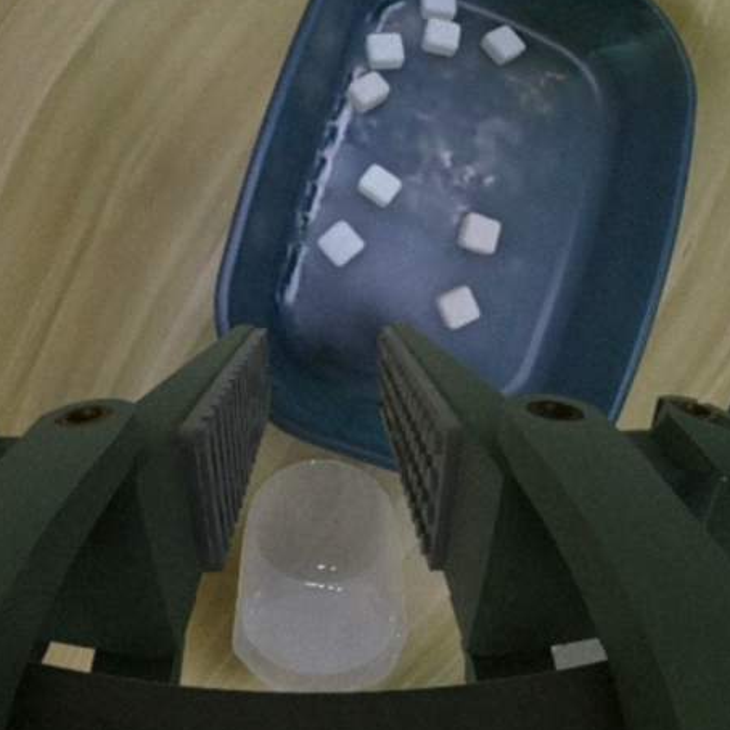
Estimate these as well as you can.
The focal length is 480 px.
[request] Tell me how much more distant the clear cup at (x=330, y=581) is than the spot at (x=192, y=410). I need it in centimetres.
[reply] 9.0
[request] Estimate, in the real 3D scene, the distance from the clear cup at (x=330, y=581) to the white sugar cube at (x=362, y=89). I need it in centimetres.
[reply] 20.2
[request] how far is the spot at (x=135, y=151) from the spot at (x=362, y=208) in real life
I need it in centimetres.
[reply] 11.8
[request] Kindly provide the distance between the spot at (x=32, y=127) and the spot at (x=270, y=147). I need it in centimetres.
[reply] 16.2
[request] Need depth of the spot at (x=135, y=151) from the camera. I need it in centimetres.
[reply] 20.4
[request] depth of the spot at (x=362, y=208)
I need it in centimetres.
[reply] 21.6
